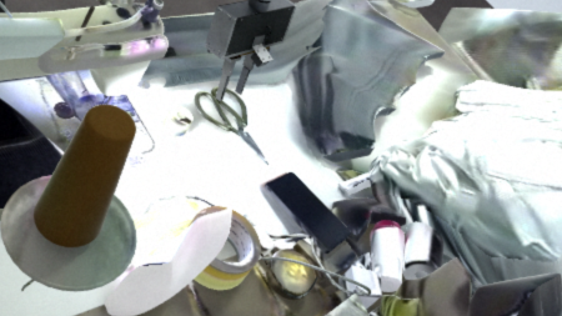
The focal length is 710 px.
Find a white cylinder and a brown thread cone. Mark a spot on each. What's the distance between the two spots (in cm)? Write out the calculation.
White cylinder: at (391, 252), depth ≈ 116.2 cm
Brown thread cone: at (90, 165), depth ≈ 53.9 cm
Offset in the image plane ≈ 41.4 cm
Depth offset = 116.2 - 53.9 = 62.3 cm
Distance = sqrt(offset in the image plane^2 + depth offset^2) = sqrt(41.4^2 + 62.3^2) = 74.8 cm
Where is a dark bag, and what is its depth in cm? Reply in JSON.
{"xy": [527, 304], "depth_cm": 94.1}
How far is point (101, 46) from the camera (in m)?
0.933
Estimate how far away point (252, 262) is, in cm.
102.1
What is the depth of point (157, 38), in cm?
100.9
